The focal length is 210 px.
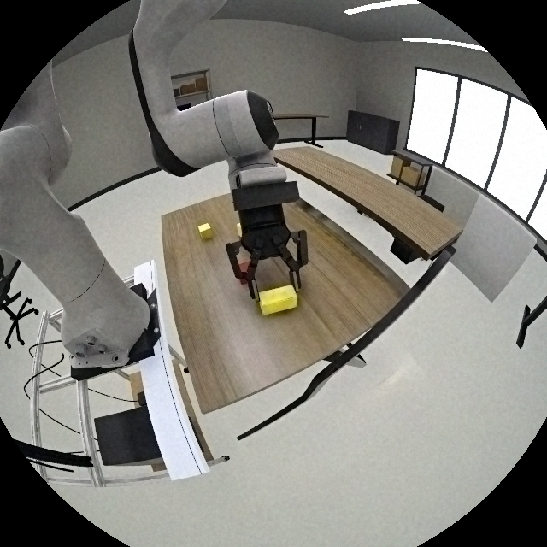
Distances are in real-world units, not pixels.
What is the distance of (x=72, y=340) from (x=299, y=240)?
1.435ft

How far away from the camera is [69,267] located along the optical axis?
0.600 feet

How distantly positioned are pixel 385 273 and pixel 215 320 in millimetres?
369

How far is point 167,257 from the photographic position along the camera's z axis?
48.9 cm

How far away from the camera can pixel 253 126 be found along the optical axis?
0.700 ft

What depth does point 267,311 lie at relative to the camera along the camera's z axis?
13.93 inches

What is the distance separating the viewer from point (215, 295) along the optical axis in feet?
1.325

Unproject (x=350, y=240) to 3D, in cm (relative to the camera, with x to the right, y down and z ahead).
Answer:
(19.5, -8.3, 50.9)

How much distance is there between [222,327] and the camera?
354mm

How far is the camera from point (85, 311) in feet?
0.733

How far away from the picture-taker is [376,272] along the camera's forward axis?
434mm

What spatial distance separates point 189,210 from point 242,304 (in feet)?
1.432

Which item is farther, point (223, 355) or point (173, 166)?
point (223, 355)

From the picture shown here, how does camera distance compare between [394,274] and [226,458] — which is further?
[226,458]

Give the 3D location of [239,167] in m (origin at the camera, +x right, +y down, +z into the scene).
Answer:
(-0.052, -0.165, 0.299)

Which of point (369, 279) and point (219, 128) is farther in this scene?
point (369, 279)

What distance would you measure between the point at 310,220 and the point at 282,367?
1.337 feet
